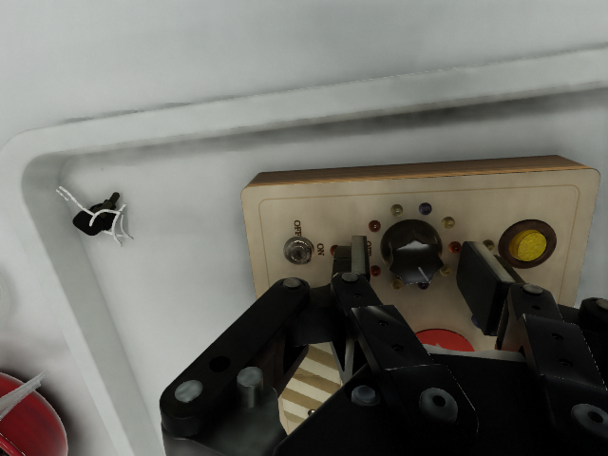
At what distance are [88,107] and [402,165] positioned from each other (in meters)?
0.17

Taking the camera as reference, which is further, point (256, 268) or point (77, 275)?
point (77, 275)

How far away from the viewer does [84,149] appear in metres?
0.18

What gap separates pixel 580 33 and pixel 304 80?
12.2 centimetres

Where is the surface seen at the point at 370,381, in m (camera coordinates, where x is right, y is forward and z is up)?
(0.015, 0.084, -0.034)

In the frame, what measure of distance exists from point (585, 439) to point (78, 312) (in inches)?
9.29

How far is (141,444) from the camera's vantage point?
261 millimetres

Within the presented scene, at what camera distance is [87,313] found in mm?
223

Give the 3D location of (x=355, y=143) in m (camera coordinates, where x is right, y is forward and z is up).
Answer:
(0.025, 0.183, 0.041)

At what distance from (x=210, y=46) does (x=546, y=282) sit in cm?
19.1

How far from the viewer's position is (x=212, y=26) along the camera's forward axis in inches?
6.97

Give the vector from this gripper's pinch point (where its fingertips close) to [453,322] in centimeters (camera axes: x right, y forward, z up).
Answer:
(2.5, 1.6, -3.3)

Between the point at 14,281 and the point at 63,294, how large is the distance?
0.226ft

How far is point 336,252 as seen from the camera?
152 millimetres

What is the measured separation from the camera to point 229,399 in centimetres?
8.1

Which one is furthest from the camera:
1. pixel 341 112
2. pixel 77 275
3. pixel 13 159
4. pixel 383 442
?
pixel 77 275

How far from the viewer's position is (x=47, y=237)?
20.1cm

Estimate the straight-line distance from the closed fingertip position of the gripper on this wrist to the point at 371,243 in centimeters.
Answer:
1.8

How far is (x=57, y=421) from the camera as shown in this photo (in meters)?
0.27

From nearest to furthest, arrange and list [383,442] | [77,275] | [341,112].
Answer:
[383,442]
[341,112]
[77,275]

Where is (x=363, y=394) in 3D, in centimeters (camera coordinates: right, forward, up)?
(1.3, 8.0, -3.6)

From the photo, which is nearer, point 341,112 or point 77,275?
point 341,112

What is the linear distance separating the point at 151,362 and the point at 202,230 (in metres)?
0.11

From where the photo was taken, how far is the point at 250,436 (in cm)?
7.5

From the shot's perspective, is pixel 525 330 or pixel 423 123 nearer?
pixel 525 330

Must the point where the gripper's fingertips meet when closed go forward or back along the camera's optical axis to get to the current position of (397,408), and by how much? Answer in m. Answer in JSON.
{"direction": "back", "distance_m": 0.096}

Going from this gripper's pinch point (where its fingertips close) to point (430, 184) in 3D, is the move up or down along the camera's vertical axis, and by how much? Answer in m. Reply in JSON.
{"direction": "up", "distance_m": 0.031}
